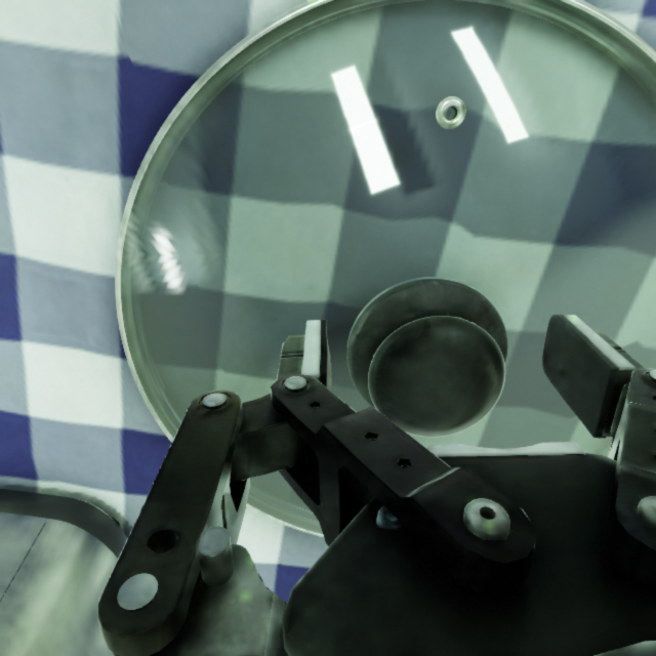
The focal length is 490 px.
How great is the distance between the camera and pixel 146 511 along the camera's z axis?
0.271ft

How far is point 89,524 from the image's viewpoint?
24.0 centimetres

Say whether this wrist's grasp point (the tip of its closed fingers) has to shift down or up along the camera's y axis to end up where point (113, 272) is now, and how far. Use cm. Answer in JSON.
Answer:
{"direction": "up", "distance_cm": 2.4}

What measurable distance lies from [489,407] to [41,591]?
19.9 centimetres

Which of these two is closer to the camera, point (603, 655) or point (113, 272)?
point (603, 655)

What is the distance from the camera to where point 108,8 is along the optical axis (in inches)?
6.56

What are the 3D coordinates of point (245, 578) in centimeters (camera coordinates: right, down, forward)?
(-1.3, 4.0, 7.9)

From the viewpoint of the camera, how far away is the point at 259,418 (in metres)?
0.12

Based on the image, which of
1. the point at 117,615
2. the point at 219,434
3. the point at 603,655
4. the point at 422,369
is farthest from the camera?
the point at 422,369

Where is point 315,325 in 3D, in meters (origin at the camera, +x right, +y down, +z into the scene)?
(-0.004, -0.001, 0.152)

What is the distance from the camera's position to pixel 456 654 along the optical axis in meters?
0.06

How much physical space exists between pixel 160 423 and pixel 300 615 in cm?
17.1

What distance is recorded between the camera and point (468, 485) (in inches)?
3.04

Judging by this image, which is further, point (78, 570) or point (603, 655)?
point (78, 570)

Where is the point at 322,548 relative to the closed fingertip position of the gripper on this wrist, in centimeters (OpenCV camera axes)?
(-3.9, 12.2, 10.3)

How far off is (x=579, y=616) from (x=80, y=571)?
22.5cm

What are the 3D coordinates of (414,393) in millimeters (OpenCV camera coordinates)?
(28, 21, 161)

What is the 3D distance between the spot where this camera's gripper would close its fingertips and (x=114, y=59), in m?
0.15

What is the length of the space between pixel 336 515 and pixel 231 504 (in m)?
0.02

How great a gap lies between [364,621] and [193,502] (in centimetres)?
3.5

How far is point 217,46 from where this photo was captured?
17.1 centimetres

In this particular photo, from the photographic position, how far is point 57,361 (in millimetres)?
224

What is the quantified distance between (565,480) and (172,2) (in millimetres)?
184

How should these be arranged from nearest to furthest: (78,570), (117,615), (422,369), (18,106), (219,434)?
(117,615) → (219,434) → (422,369) → (18,106) → (78,570)

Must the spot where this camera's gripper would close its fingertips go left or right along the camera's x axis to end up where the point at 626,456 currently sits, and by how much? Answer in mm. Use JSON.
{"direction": "right", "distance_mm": 17}

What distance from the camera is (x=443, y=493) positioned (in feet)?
0.25

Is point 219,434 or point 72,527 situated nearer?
point 219,434
